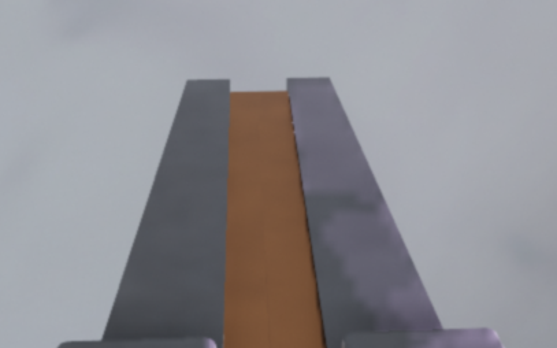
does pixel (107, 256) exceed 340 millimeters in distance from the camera No
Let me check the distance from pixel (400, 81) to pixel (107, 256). ~74 millimeters
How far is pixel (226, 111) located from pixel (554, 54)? ~140 millimeters
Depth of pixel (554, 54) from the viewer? ~198 millimeters
